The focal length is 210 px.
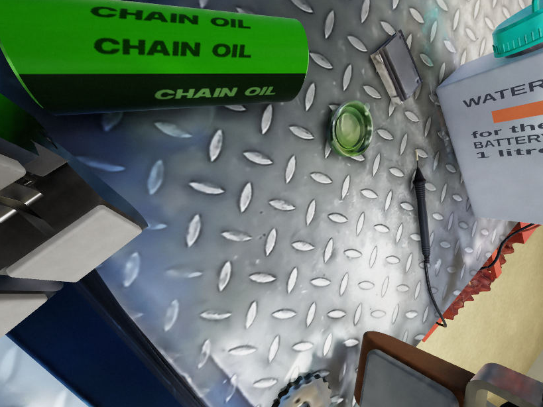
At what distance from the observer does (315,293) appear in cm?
21.7

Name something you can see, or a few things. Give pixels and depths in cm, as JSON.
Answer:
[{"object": "metal sprocket", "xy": [319, 396], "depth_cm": 21.9}, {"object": "green cylinder", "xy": [126, 43], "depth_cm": 9.8}, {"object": "black multimeter probe", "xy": [420, 191], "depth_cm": 26.6}, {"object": "green glass cup", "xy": [347, 118], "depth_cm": 21.8}]

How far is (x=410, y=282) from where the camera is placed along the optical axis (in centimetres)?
28.6

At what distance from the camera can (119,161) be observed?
0.14 meters

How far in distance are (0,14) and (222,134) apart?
11.0 centimetres

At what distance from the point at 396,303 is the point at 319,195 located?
7.28 inches

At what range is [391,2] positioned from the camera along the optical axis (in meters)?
0.24

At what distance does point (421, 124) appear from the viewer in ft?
0.90

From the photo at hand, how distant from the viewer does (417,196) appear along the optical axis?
0.888ft

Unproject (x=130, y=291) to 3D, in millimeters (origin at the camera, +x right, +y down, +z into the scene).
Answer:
(-101, 63, 141)

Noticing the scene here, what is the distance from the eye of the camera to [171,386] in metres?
0.14

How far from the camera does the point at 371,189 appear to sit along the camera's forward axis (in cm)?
24.4

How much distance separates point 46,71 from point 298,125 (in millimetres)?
161

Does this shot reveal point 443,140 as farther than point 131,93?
Yes

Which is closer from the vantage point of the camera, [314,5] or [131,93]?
[131,93]

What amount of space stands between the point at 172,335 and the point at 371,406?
0.473 feet

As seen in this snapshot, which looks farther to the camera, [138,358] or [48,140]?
[138,358]

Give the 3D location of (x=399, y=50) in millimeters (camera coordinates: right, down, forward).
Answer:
(124, -150, 231)
